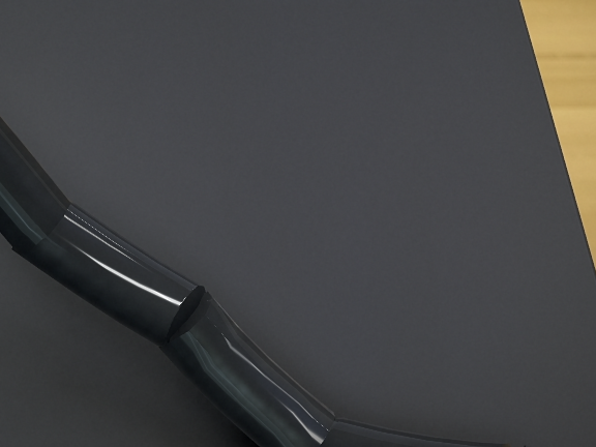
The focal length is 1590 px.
### Can you see whether pixel (x=505, y=161) or pixel (x=199, y=337) is farther from the camera?
Pixel (x=505, y=161)

### From the viewpoint of this shot, is pixel (x=414, y=110) under 20 cm away? True or false?
False

### What depth would a depth sensor at the camera report for pixel (x=545, y=125) in cm?
37.1 cm

### How much distance separates the camera from pixel (x=360, y=128) in cm?
36.2 cm

### Is pixel (x=536, y=238) more distant from the camera than 69 cm? True or false?
False

### Let me check the distance from pixel (x=360, y=128) to pixel (x=315, y=300). Measure in cm.
4.7 cm

### Now find how far pixel (x=199, y=337) is from pixel (x=545, y=125). Measure in cm.
11.5 cm

